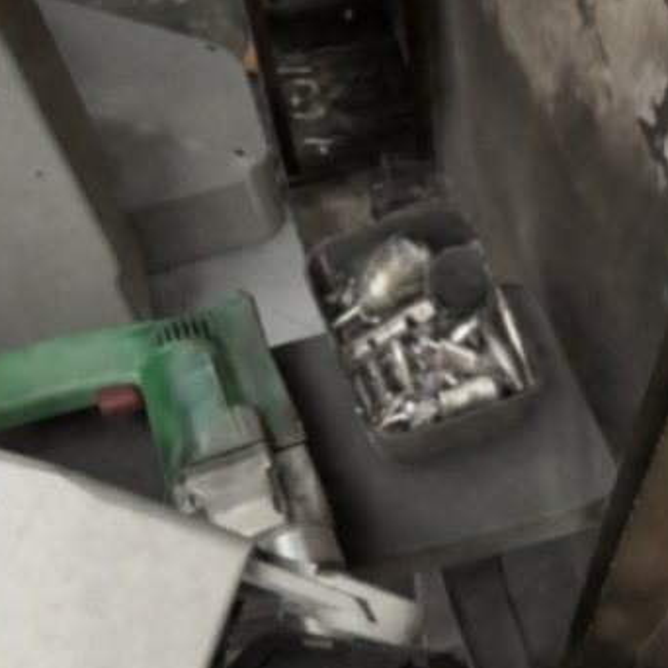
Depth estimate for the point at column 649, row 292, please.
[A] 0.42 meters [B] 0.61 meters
B
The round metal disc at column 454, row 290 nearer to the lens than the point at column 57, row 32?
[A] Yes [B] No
A
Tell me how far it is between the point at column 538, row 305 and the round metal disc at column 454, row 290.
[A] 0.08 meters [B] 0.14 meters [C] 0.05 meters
A
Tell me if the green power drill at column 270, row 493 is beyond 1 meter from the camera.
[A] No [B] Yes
A
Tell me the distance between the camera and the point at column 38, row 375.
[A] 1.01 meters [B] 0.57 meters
B
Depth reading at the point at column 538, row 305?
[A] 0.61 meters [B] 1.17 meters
A
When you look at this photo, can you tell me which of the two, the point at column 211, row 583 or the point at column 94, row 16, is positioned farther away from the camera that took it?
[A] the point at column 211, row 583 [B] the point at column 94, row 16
B
